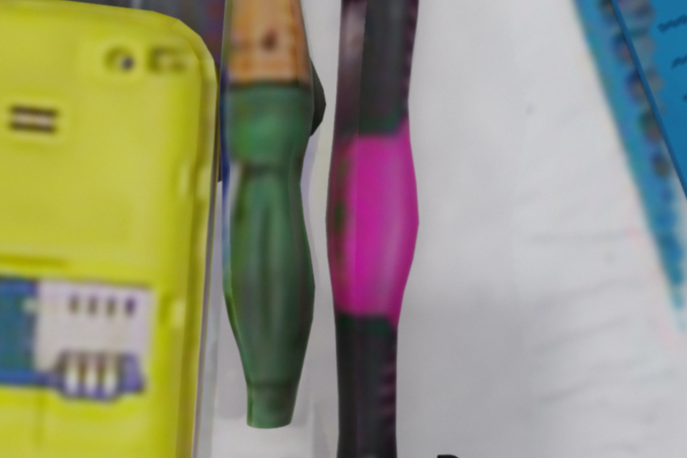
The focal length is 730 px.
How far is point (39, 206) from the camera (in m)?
0.10
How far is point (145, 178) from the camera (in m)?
0.10
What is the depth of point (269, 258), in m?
0.10
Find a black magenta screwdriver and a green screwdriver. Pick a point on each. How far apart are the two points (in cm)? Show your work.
Black magenta screwdriver: at (359, 183), depth ≈ 10.6 cm
Green screwdriver: at (260, 189), depth ≈ 10.5 cm
Gap in the image plane ≈ 1.4 cm
Depth gap = 10.6 − 10.5 = 0.1 cm
Total distance = √(gap in the image plane² + depth gap²) = √(1.4² + 0.1²) = 1.4 cm
